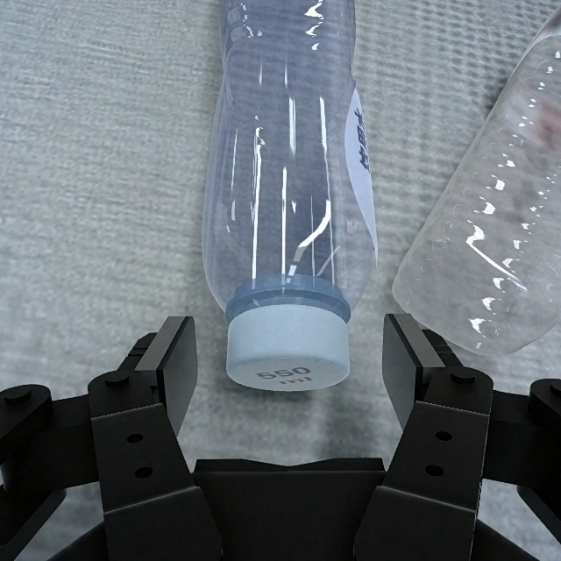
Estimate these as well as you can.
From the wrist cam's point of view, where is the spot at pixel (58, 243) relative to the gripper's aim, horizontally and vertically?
Just 8.5 cm left and 2.0 cm up.
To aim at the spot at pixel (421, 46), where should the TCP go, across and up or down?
Jog 6.9 cm right and 10.0 cm up.
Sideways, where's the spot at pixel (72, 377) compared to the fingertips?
Around 7.1 cm left.
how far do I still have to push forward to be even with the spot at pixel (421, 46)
About 16.0 cm.
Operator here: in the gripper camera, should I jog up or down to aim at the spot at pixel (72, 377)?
Nudge it down.
